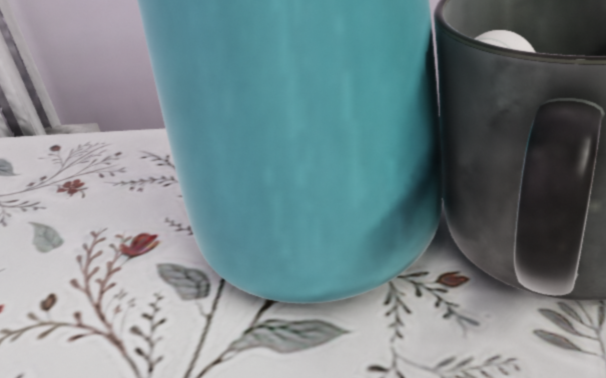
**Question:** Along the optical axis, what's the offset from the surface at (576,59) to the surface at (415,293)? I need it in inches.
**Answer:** Approximately 2.5 inches

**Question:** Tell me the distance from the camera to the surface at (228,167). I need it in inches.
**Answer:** Approximately 6.7 inches

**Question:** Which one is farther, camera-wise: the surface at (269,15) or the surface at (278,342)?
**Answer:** The surface at (278,342)

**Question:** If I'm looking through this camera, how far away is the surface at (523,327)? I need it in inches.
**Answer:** Approximately 7.3 inches

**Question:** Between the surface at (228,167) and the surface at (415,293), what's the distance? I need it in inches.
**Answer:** Approximately 3.2 inches

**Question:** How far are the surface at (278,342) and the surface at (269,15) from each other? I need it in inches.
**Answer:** Approximately 4.3 inches

